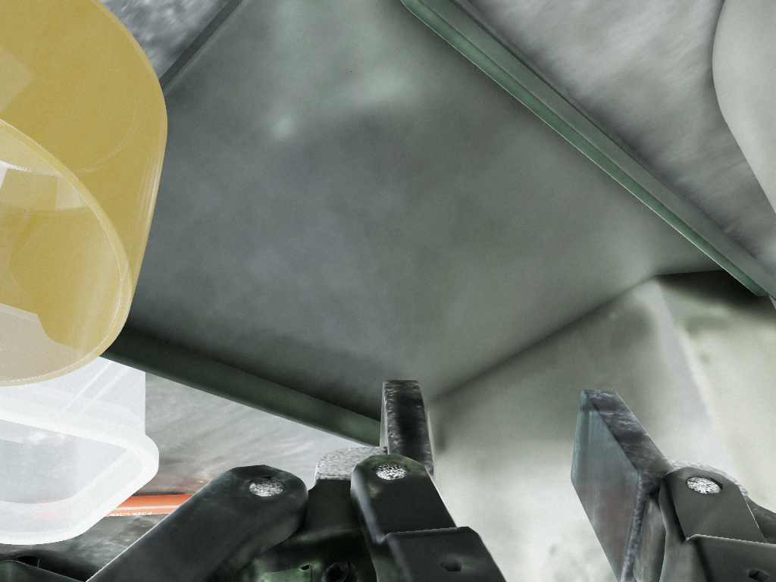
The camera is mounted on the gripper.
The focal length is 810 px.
* **range to the spot at (263, 0):** 0.25 meters.
* **Wrist camera up/down from the gripper axis toward the spot at (263, 0):** Up.
* **sideways and up-down fingertip shift to the spot at (262, 145):** Left by 0.06 meters, up by 0.04 meters.
* **the spot at (263, 0) L-R distance from jaws:** Left by 0.06 meters.
* **alignment offset from the gripper's centerline to the spot at (235, 184):** Left by 0.08 meters, up by 0.03 meters.
